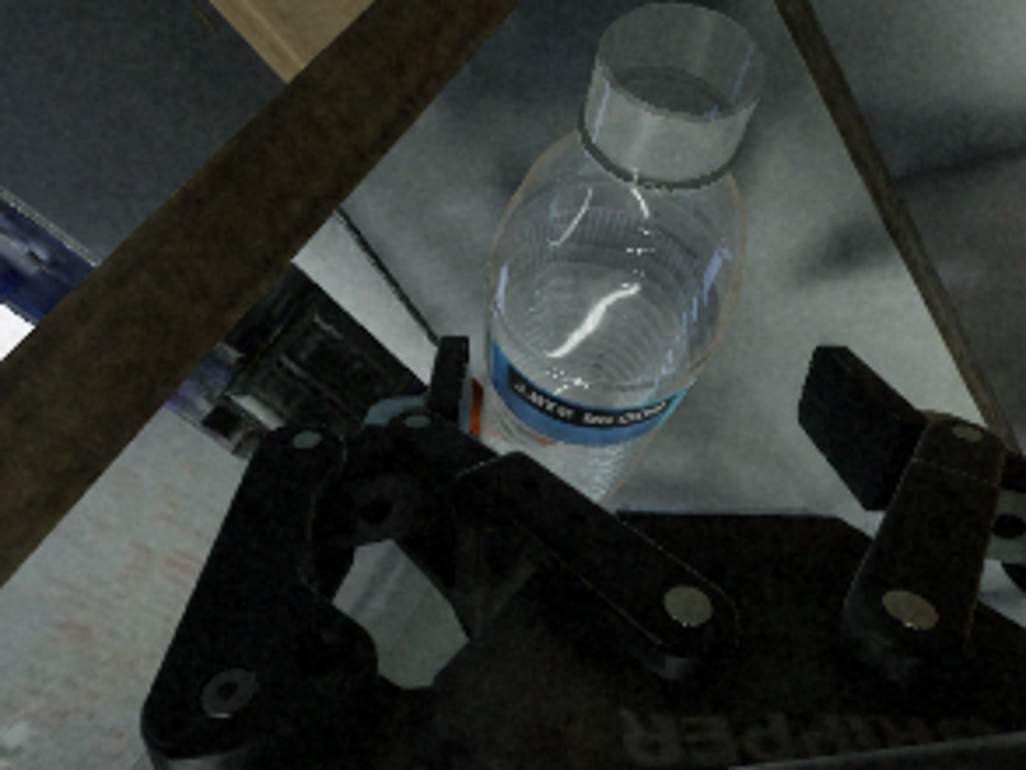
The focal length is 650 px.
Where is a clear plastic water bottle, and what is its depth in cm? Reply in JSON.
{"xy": [663, 201], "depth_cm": 12.5}
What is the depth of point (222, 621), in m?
0.076
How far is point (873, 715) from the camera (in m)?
0.069
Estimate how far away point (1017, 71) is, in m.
0.376
